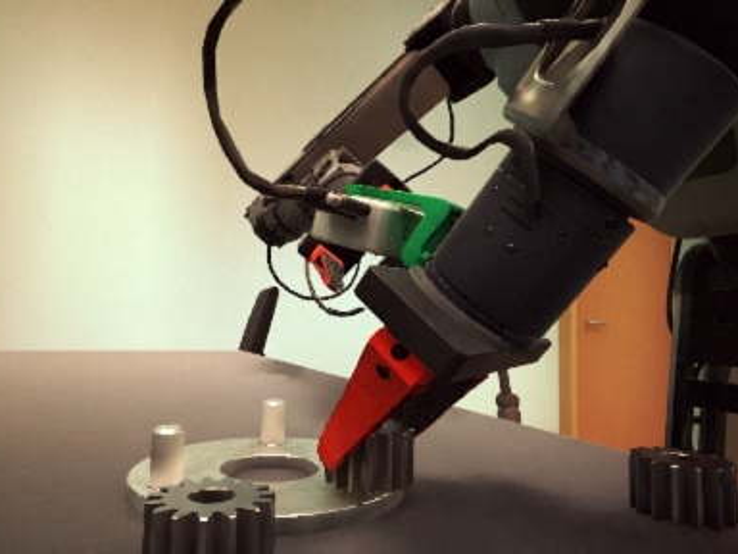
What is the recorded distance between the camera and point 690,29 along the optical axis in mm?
177

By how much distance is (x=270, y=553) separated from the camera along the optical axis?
0.17 metres

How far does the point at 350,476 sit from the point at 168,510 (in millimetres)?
92

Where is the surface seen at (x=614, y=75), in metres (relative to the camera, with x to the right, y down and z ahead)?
(0.080, -0.066, 0.179)

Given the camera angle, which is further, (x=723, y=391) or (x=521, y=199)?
(x=723, y=391)

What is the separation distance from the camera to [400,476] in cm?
23.9

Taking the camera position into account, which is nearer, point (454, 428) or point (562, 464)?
point (562, 464)

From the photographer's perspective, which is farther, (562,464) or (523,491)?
(562,464)

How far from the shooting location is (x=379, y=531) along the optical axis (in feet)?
0.70

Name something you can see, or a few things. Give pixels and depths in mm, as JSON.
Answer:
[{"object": "gray gear", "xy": [702, 497], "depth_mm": 233}]

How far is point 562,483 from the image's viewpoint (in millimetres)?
291

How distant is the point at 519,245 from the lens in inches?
7.67

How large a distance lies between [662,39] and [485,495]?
20.8 cm

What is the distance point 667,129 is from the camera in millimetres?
177

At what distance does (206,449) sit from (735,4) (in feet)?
1.00

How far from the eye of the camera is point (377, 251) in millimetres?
236

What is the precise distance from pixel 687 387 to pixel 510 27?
596 mm

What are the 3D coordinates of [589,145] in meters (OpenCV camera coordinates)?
(0.073, -0.044, 0.181)
